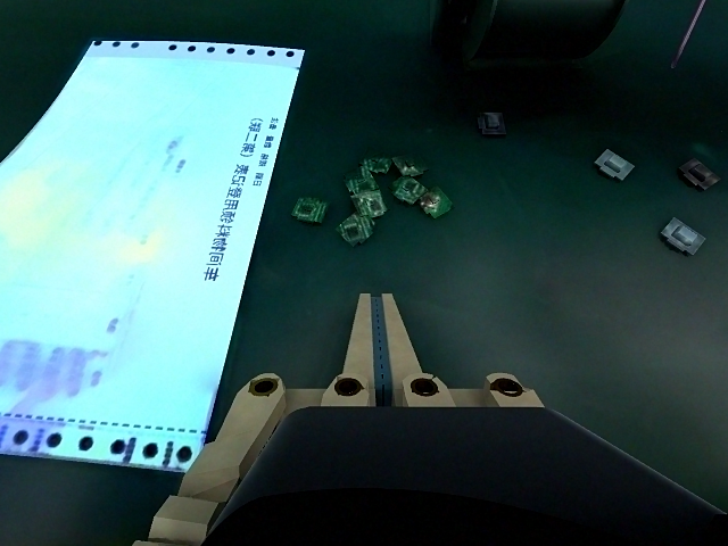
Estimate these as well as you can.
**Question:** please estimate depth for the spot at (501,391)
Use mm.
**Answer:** The spot at (501,391) lies at roughly 70 millimetres from the camera.

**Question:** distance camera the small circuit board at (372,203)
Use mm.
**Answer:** The small circuit board at (372,203) lies at roughly 163 millimetres from the camera.

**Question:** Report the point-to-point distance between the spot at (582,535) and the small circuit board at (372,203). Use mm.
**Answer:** distance from the spot at (582,535) to the small circuit board at (372,203) is roughly 148 millimetres

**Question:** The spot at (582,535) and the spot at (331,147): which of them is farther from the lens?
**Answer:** Depth comparison of the spot at (582,535) and the spot at (331,147): the farther is the spot at (331,147).

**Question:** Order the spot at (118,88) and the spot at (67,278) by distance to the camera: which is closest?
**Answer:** Between the spot at (118,88) and the spot at (67,278), the one more in the foreground is the spot at (67,278).

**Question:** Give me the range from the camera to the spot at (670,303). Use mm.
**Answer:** The z-distance from the camera to the spot at (670,303) is 147 millimetres.

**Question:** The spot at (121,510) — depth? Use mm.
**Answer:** From where the picture was taken, the spot at (121,510) is about 118 millimetres away.

